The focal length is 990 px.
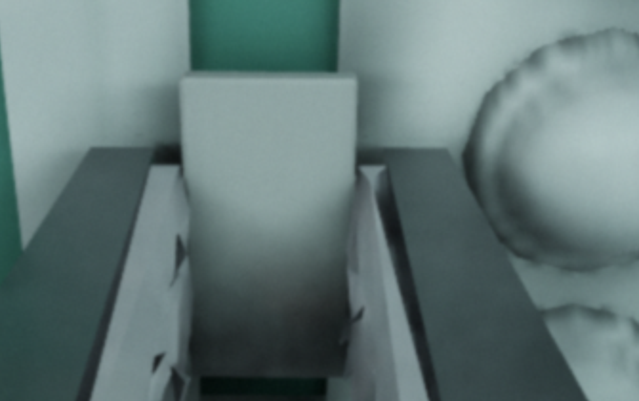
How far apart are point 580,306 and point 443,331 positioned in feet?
0.120

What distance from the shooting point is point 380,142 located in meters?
0.074

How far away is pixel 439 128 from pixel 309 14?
13mm

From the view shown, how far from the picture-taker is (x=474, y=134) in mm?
74

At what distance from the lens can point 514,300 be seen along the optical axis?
5.1cm

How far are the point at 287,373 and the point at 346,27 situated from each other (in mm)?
25

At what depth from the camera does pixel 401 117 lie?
74 millimetres

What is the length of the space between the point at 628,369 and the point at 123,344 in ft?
0.159

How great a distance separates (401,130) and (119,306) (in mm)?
30

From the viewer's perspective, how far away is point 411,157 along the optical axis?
0.220 ft

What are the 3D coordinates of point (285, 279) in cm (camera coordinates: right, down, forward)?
(-0.2, 0.5, 6.9)

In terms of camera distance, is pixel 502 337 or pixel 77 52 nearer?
pixel 502 337

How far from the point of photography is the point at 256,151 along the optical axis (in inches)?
2.55

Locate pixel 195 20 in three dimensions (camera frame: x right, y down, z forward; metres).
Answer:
(-0.009, -0.013, 0.072)

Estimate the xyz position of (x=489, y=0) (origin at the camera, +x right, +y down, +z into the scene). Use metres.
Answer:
(0.012, -0.014, 0.070)

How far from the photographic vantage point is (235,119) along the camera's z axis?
0.209 feet

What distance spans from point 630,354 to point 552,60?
0.027m

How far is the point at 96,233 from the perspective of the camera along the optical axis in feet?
0.186

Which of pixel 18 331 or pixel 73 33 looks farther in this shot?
pixel 73 33

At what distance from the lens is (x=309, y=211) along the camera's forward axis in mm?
67
